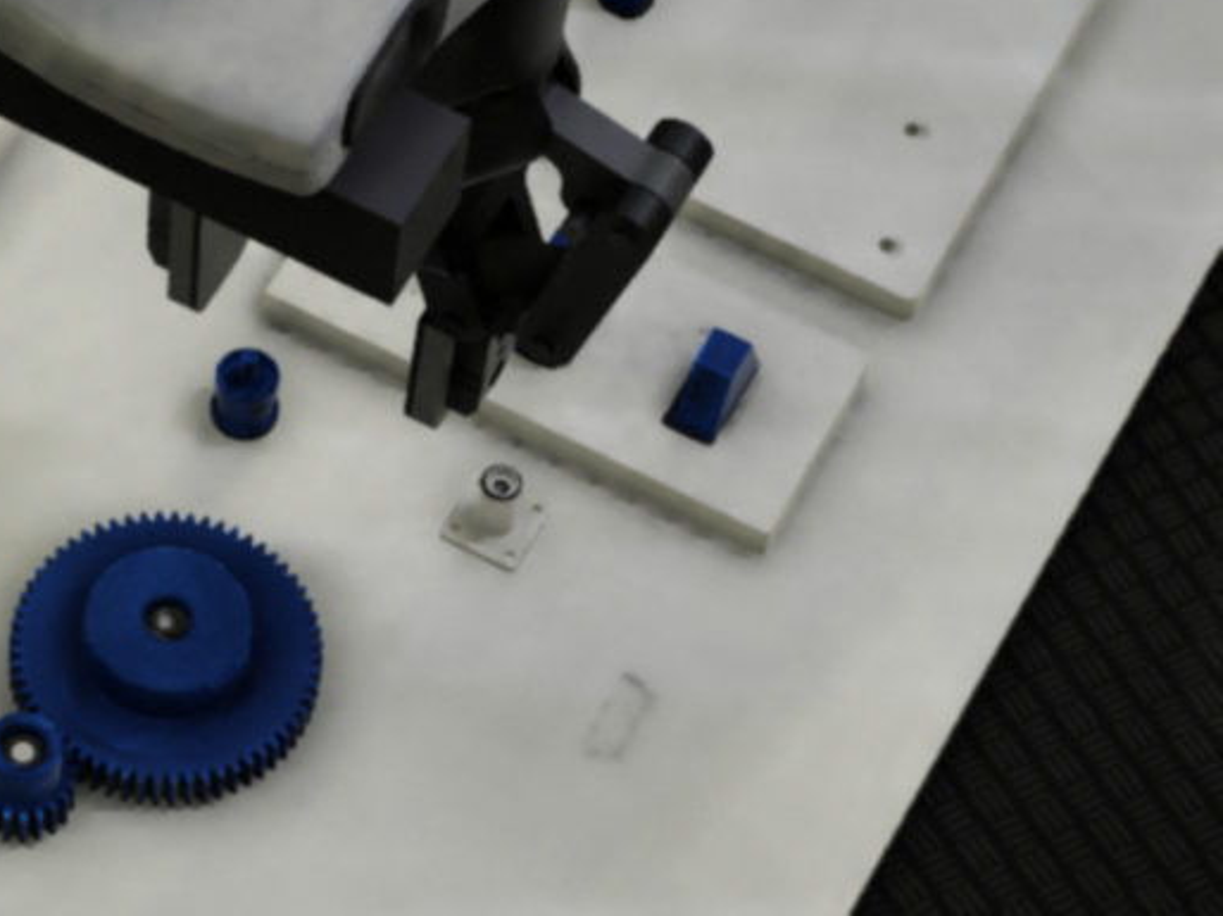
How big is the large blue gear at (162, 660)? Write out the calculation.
Physical size ≈ 6.2 cm
Edges: (9, 660), (323, 660)
Apparent size = 323 − 9 = 314 px
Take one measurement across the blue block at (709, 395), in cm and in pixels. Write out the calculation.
Physical size ≈ 2.2 cm
Edges: (692, 430), (738, 338)
Apparent size = √((738 − 692)² + (430 − 338)²) = 103 px
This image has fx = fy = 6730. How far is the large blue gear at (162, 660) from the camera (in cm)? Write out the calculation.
Distance = focal length × physical size / apparent size = 6730 × 6.2 / 314 = 132.9 cm
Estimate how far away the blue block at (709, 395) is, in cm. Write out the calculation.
Distance = focal length × physical size / apparent size = 6730 × 2.2 / 103 = 143.7 cm
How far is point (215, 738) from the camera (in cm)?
132.5
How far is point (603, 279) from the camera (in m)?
1.226
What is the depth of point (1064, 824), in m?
1.345
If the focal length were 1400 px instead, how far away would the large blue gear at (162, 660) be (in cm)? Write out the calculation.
Distance = focal length × physical size / apparent size = 1400 × 6.2 / 314 = 27.6 cm
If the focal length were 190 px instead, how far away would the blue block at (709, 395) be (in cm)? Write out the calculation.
Distance = focal length × physical size / apparent size = 190 × 2.2 / 103 = 4.1 cm
